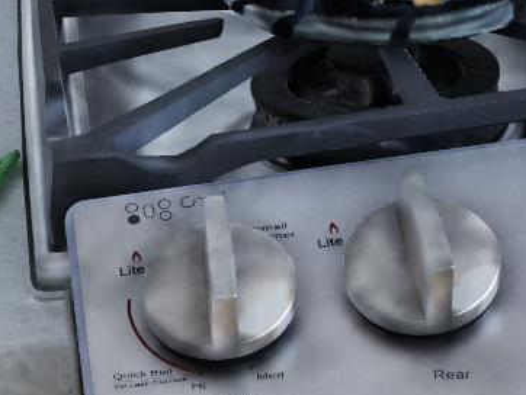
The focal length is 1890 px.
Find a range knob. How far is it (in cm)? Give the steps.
Location: (205, 307)
Opposite edges: (161, 246), (279, 341)
Size in the image = sqrt((279 - 161)^2 + (341 - 246)^2) = 151 px
True size ≈ 5.3 cm
Depth = focal length * true size / size in the image = 1890 * 5.3 / 151 = 66.3 cm
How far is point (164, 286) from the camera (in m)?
0.64
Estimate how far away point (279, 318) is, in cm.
62.4
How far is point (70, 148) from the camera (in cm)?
70.6
